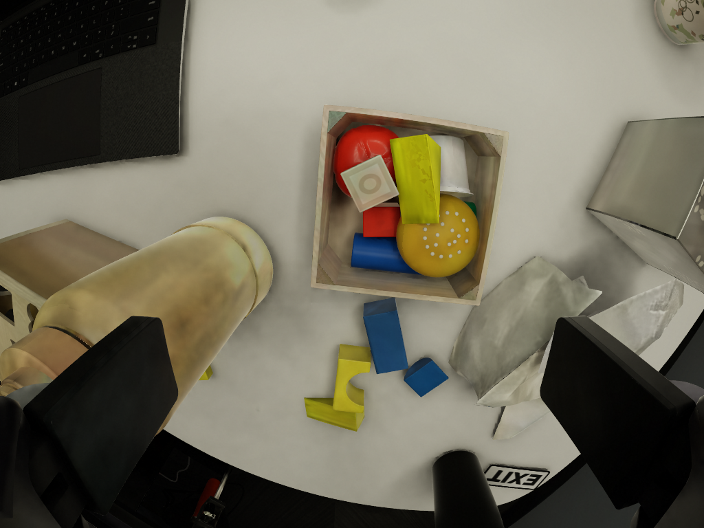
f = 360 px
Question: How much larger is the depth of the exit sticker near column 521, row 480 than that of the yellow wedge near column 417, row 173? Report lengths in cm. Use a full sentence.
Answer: The range offset of the exit sticker near column 521, row 480 beyond the yellow wedge near column 417, row 173 is 15.0cm.

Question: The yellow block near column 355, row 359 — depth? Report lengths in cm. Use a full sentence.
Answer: The yellow block near column 355, row 359 lies at roughly 32.0cm from the camera.

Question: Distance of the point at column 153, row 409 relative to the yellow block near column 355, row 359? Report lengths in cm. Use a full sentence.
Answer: The vector from the yellow block near column 355, row 359 to the point at column 153, row 409 has a length of 26.8cm.

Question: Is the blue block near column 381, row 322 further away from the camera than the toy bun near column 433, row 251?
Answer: Yes.

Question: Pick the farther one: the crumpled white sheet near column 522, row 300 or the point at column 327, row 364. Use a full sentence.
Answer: Between the crumpled white sheet near column 522, row 300 and the point at column 327, row 364, the object deeper in the scene is the point at column 327, row 364.

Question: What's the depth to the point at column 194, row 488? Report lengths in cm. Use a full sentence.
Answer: The point at column 194, row 488 lies at roughly 146.5cm from the camera.

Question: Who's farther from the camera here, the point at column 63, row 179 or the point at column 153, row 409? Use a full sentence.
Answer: Comparing the point at column 63, row 179 with the point at column 153, row 409, the object at greater depth is the point at column 63, row 179.

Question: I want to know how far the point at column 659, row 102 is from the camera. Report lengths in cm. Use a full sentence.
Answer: From the lens, the point at column 659, row 102 is about 25.7cm away.

